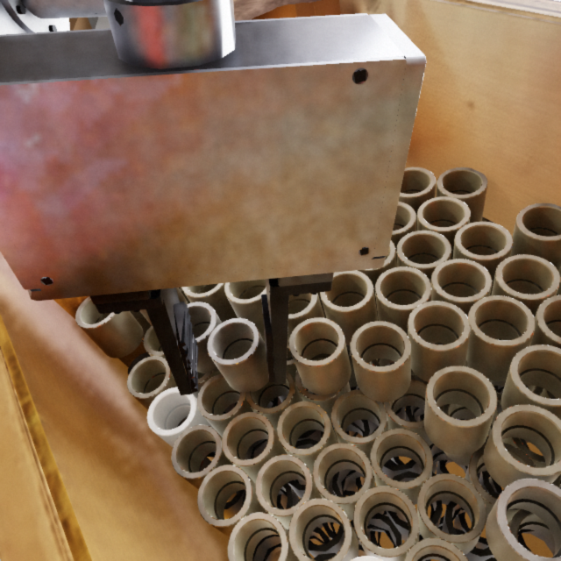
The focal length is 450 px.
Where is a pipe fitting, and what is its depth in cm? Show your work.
Pixel: (224, 348)
Opposite edges: (221, 323), (263, 386)
Size in the image = sqrt((263 - 221)^2 + (386 - 323)^2) = 76 px
Physical size ≈ 4.8 cm
Distance = focal length * physical size / size in the image = 450 * 4.8 / 76 = 28.4 cm
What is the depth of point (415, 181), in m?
0.328
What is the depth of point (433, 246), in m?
0.288
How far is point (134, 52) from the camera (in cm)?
12.4
